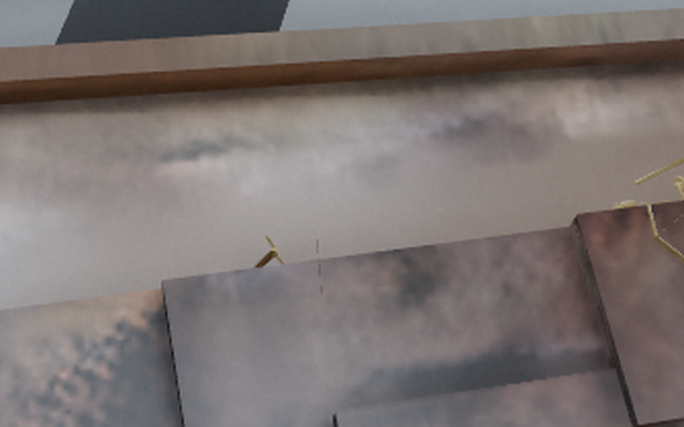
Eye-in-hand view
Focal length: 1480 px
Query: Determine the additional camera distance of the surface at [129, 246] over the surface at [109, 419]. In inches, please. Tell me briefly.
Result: That's about 1.8 inches.
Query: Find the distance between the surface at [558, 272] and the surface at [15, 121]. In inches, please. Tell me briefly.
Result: That's roughly 5.3 inches.
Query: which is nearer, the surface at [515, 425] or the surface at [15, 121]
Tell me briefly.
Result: That's the surface at [515, 425].
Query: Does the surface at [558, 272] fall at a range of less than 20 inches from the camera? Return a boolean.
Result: True
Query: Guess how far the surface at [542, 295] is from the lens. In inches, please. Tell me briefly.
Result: Approximately 12.4 inches.
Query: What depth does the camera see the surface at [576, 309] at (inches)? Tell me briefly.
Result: Roughly 12.4 inches from the viewpoint.
